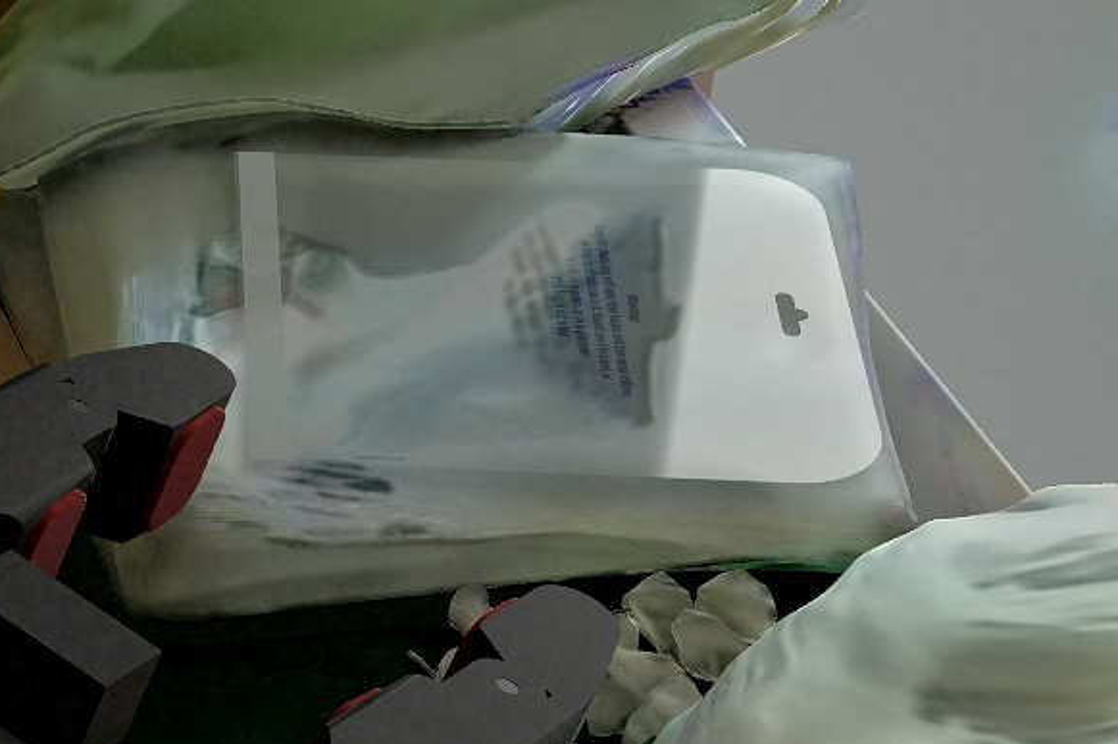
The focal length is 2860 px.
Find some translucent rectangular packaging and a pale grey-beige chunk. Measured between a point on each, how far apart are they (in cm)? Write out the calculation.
Translucent rectangular packaging: at (635, 308), depth ~ 88.9 cm
Pale grey-beige chunk: at (737, 610), depth ~ 81.2 cm
Gap in the image plane ~ 9.4 cm
Depth gap = 88.9 - 81.2 = 7.7 cm
Straight-line distance = sqrt(gap in the image plane**2 + depth gap**2) = sqrt(9.4**2 + 7.7**2) = 12.2 cm
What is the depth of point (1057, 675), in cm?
76.5
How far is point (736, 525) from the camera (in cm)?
82.7
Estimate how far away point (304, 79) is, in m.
0.964
